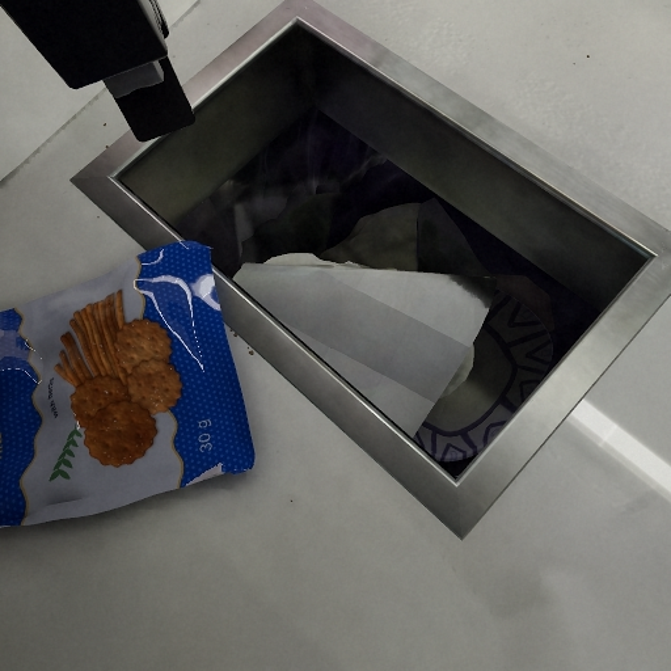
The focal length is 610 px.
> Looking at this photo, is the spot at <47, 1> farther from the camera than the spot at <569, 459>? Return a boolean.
false
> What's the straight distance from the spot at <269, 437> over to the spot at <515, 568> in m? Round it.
approximately 0.12 m
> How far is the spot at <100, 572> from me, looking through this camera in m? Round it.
approximately 0.28 m
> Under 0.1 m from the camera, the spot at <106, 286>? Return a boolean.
false
